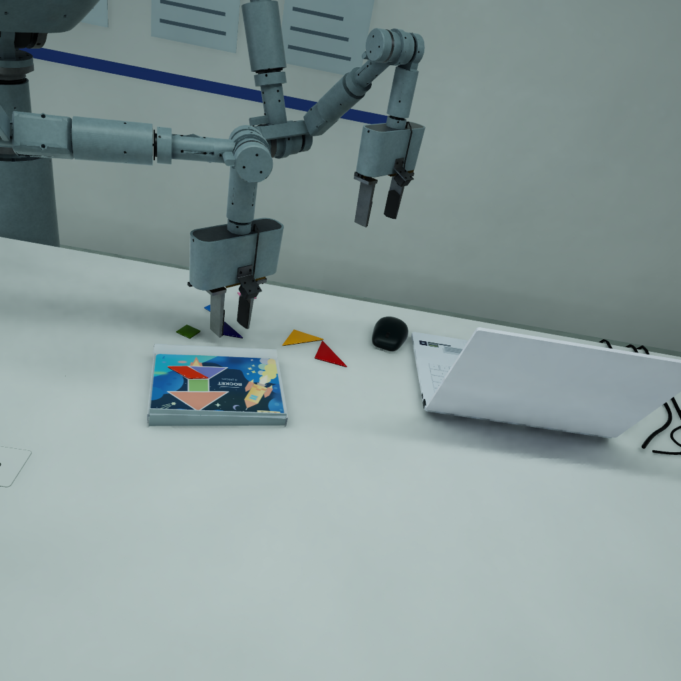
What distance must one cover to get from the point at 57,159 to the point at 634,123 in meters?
2.218

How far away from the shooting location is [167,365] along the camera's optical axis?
3.024 feet

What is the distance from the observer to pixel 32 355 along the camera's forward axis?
0.921 m

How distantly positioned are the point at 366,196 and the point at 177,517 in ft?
2.269

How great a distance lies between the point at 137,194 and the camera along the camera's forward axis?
2461 millimetres

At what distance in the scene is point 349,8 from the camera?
207.2 centimetres

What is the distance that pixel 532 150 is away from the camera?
7.620 feet

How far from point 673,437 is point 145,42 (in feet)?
6.827

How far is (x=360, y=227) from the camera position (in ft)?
8.243

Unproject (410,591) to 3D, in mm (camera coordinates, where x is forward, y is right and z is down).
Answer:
(700, 81, 290)

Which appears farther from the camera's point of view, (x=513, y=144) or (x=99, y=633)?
(x=513, y=144)

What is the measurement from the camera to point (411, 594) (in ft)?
2.285

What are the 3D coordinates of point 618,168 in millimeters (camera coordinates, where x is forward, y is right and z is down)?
(2352, 1079, -667)

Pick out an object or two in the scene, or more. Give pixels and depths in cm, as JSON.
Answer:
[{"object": "white laptop", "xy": [564, 375], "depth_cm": 83.5}, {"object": "black computer mouse", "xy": [388, 330], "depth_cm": 111.3}]

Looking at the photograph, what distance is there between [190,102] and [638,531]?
206.8 cm

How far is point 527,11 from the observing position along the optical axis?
2.067 meters

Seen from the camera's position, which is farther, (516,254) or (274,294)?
(516,254)
